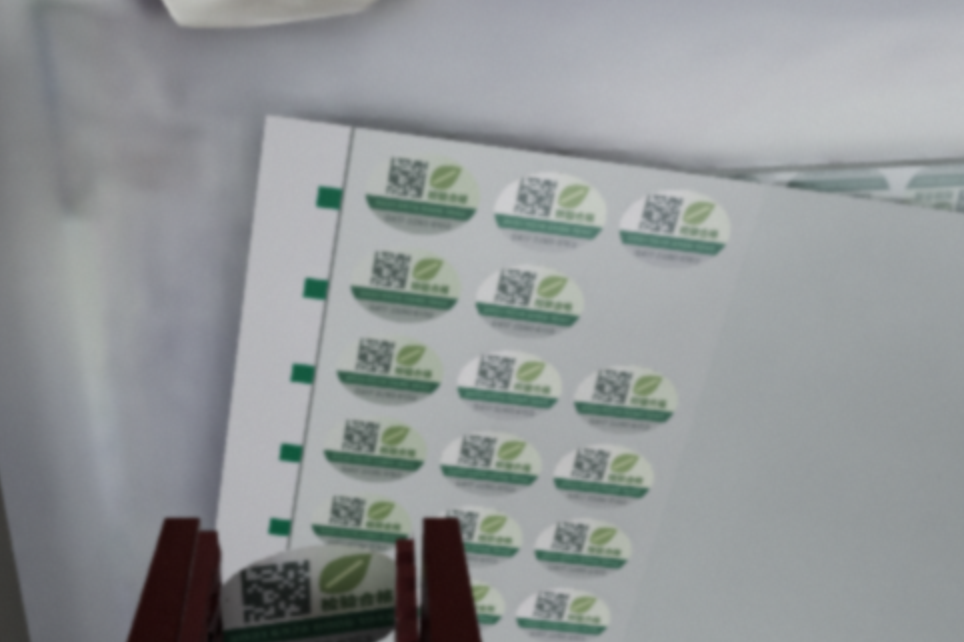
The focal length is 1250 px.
Edge to edge, the green sticker located at x=623, y=395 spans 23 millimeters.
Edge to edge, the oval green sticker located at x=543, y=225 spans 23 millimeters.
Going straight from the green sticker located at x=623, y=395 to the oval green sticker located at x=543, y=225 covers 46 millimeters.
The estimated depth of the green sticker located at x=623, y=395 from the camera is 276 millimeters.
